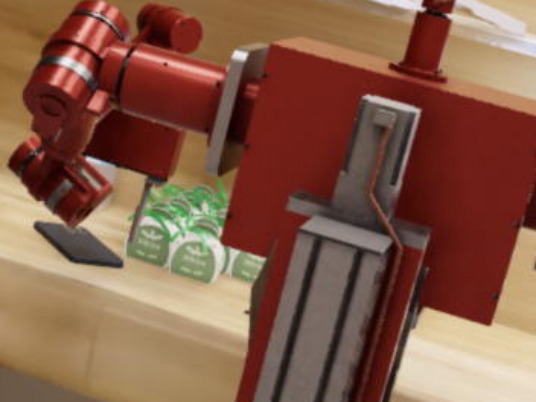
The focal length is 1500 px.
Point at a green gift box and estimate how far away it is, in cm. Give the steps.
Location: (195, 248)
Edge pixels: (189, 278), (206, 217)
Size in the image = sqrt((206 - 189)^2 + (278 - 217)^2) = 63 px
Real size ≈ 9.8 cm
Depth = focal length * real size / size in the image = 1500 * 9.8 / 63 = 233.3 cm
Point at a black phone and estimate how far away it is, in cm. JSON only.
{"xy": [75, 242], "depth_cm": 227.6}
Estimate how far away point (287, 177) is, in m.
1.599
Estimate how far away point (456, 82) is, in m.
1.651
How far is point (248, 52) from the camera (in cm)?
161.6
